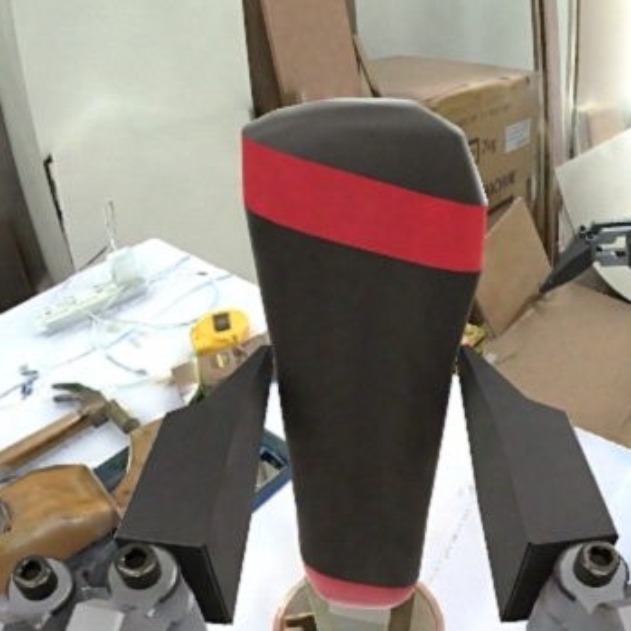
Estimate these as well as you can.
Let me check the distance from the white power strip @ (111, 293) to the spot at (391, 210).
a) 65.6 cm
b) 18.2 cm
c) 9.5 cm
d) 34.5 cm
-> a
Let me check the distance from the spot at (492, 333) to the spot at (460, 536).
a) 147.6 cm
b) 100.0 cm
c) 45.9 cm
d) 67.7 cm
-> a
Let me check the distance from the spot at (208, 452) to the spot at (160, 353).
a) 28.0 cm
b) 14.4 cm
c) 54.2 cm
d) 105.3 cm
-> c
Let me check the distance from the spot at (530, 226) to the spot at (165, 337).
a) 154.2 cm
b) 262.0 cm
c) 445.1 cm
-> a
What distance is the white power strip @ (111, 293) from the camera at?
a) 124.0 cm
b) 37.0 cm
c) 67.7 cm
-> c
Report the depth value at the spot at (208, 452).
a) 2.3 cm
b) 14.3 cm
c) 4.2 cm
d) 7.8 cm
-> d
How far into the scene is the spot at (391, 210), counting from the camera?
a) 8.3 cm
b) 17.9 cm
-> a
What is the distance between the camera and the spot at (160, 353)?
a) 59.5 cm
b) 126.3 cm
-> a
